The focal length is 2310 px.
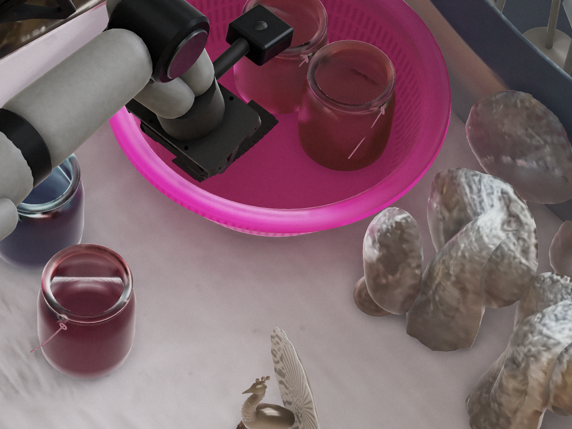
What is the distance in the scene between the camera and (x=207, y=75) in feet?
6.142

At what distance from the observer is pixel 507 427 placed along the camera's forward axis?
6.363ft

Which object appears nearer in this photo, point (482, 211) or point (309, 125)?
point (482, 211)

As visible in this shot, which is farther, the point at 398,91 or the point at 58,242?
the point at 398,91

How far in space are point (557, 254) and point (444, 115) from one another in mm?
159

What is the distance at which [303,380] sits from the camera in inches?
73.35

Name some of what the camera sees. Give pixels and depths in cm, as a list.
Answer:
- red glass jar (350, 77): 210.4 cm
- peacock ornament (304, 401): 187.4 cm

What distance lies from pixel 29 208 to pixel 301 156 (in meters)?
0.289

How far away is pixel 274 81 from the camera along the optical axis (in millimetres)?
2077

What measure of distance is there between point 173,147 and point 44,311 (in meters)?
0.174

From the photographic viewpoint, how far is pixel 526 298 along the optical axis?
1932mm

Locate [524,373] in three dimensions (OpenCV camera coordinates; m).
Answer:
(0.195, 0.130, 1.893)

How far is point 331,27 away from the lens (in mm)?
2149

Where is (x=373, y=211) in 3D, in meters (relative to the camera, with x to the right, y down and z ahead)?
(0.075, -0.003, 1.978)

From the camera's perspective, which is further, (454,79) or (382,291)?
(454,79)

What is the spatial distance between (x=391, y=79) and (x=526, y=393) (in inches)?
12.33

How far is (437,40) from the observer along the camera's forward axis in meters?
2.102

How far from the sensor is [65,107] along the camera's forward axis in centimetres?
170.8
